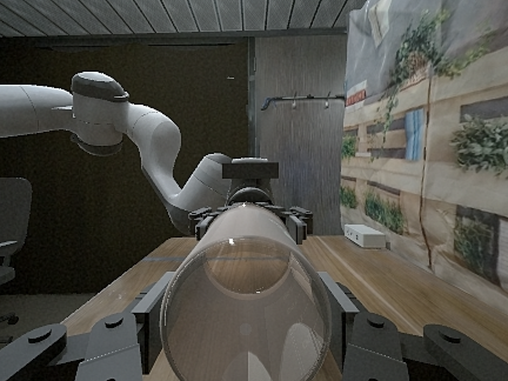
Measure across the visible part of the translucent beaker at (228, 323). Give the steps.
Physical span ≈ 6.5 cm
Endpoints: (169, 363), (312, 268)
Span in the image = √((312 − 169)² + (363 − 268)²) = 172 px
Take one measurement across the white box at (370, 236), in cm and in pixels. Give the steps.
Physical span ≈ 13.3 cm
Endpoints: (345, 236), (385, 236)
Span in the image = 385 − 345 = 40 px
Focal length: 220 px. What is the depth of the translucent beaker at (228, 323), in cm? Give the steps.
Depth = focal length × physical span ÷ span in the image = 220 × 6.5 ÷ 172 = 8.3 cm
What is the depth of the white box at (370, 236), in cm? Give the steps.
Depth = focal length × physical span ÷ span in the image = 220 × 13.3 ÷ 40 = 73.2 cm
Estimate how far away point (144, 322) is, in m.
0.077
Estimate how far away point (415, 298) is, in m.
0.412
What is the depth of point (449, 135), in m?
0.431
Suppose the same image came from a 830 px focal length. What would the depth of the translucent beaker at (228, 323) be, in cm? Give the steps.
Depth = focal length × physical span ÷ span in the image = 830 × 6.5 ÷ 172 = 31.4 cm
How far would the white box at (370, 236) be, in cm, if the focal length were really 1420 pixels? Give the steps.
Depth = focal length × physical span ÷ span in the image = 1420 × 13.3 ÷ 40 = 472.1 cm
